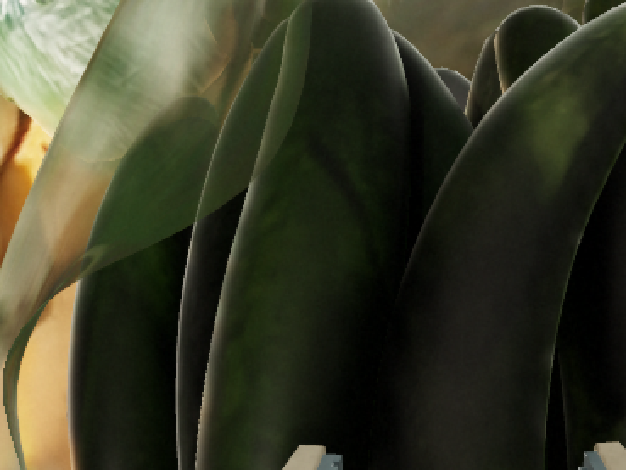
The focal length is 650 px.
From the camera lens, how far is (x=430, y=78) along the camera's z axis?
7.42 inches

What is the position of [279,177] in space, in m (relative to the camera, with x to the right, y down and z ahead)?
(-0.008, -0.013, 0.146)

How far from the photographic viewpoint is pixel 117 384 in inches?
7.12

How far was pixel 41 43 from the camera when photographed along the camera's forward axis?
825 mm

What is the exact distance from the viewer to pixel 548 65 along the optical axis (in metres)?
0.14

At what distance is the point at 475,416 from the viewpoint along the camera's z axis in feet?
0.36

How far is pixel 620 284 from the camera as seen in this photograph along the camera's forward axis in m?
0.14

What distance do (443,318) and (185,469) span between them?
8.7 centimetres

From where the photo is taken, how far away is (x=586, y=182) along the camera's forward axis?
0.13 metres

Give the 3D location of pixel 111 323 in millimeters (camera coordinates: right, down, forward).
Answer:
(-61, 26, 189)

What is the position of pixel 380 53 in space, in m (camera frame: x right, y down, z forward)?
(0.017, -0.047, 0.165)

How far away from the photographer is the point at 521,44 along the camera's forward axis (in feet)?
0.59

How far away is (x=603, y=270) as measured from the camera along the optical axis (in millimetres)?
147
